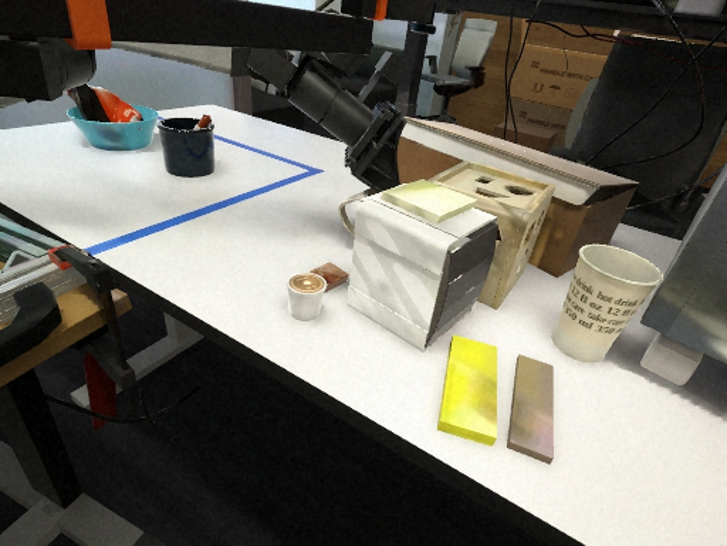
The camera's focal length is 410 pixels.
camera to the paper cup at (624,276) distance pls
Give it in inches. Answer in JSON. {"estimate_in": 19.0}
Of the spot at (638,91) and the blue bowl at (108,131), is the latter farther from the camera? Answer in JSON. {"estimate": false}
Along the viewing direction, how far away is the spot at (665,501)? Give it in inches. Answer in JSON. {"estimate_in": 13.7}
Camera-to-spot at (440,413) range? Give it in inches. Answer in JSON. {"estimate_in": 15.3}
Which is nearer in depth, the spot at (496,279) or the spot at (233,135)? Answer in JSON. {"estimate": "spot at (496,279)"}
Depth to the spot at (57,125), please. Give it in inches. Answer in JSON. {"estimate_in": 39.1}
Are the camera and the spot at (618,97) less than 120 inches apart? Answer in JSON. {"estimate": true}
